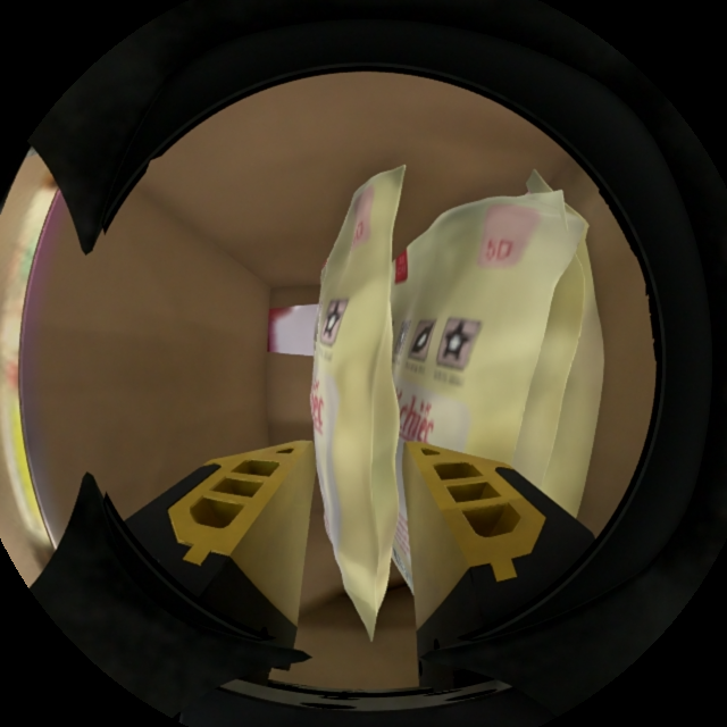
From the viewpoint of this photo, the yellow plastic bag seen at (367, 509) is 8.3 cm away.
Comparing how far point (459, 389) and point (235, 418) are from the camera, the nearer is point (459, 389).
The camera's distance to point (280, 128) comes out to 6.3 cm.
The scene depth at point (159, 176) is 7.1 cm.
Point (282, 426) lies at roughly 23.1 cm from the camera.
distance from point (393, 464) to the yellow plastic bag seen at (367, 509) is roughly 2.1 cm
The direct distance between point (333, 336) and point (235, 418) works out to 12.0 cm.
Seen from the camera, point (333, 336) lies at a depth of 9.5 cm.
